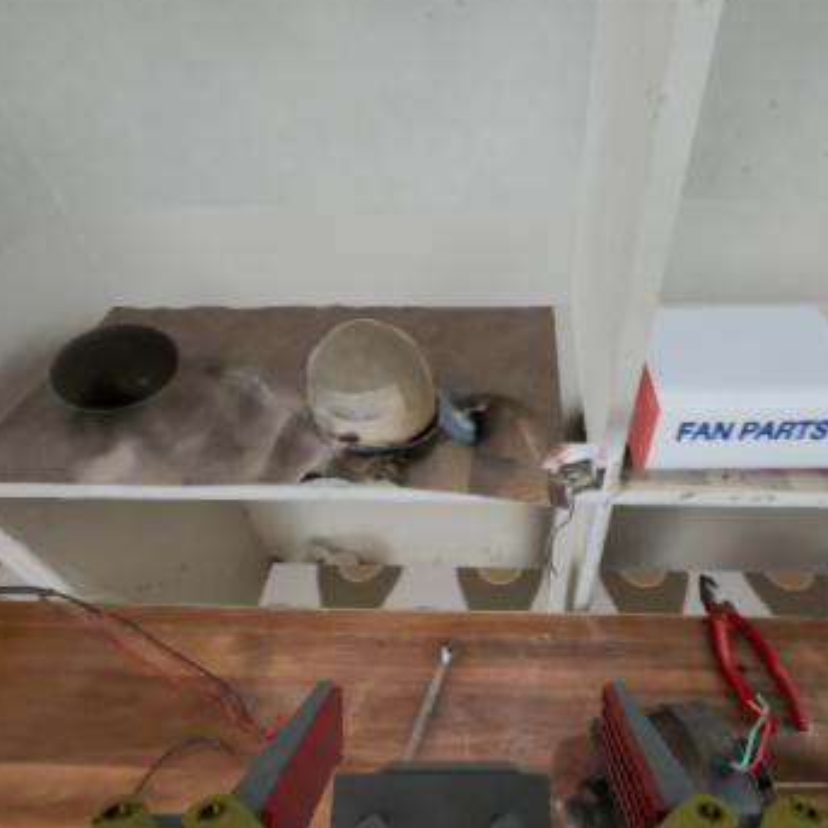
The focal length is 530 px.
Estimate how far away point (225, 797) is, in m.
0.115
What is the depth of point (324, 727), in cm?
15.6
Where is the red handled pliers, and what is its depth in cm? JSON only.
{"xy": [773, 667], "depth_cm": 54.7}
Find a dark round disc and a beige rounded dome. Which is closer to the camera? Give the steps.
Dark round disc: pixel (121, 372), depth: about 52.4 cm
Beige rounded dome: pixel (356, 363), depth: about 44.2 cm
Depths: 44.2 < 52.4
Closer to the camera: beige rounded dome
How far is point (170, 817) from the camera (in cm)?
11.6
